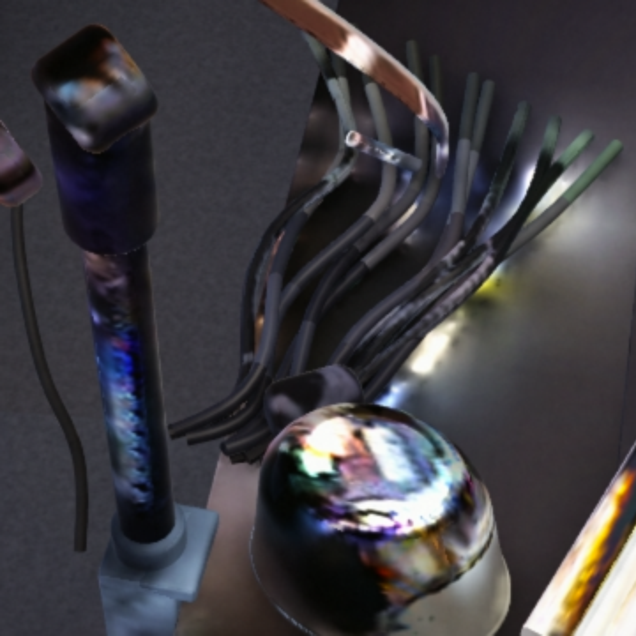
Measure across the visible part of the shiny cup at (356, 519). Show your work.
Real size ≈ 8.0 cm
Edge pixels: (254, 519), (494, 519)
Size in pixels = 494 − 254 = 240 px
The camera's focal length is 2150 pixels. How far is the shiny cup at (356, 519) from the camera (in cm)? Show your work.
Distance = focal length × real size ÷ size in pixels = 2150 × 8.0 ÷ 240 = 71.7 cm
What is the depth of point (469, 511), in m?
0.691
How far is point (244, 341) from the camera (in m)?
0.778
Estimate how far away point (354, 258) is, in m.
0.811
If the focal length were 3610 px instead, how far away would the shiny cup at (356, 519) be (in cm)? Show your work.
Distance = focal length × real size ÷ size in pixels = 3610 × 8.0 ÷ 240 = 120.3 cm
